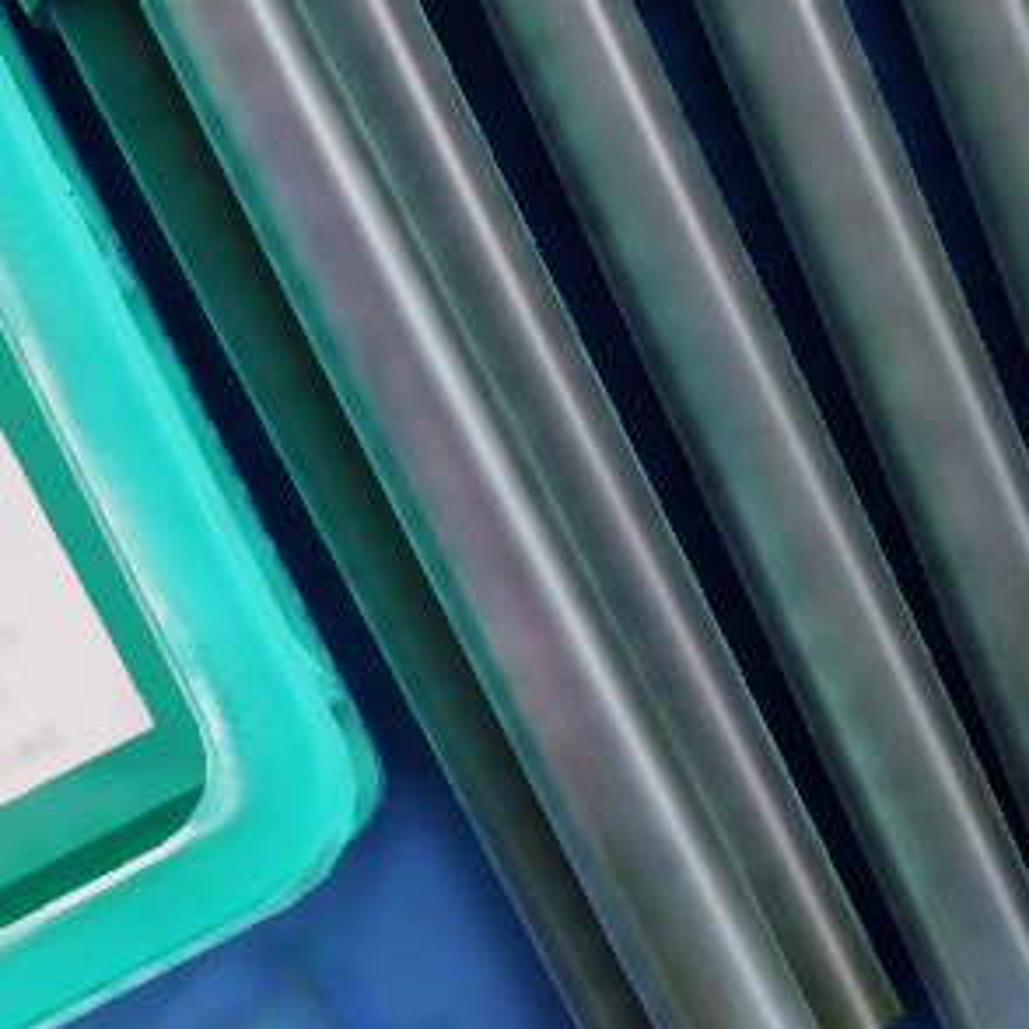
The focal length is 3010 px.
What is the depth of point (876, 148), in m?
0.503
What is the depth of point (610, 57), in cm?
50.4
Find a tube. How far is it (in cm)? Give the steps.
Position in the image: (684, 264)
Edge pixels: (707, 501), (832, 445)
Size in pixels = √((832 - 707)² + (501 - 445)²) = 137 px
True size ≈ 2.3 cm
Depth = focal length × true size / size in pixels = 3010 × 2.3 / 137 = 50.5 cm
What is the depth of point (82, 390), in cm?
37.5
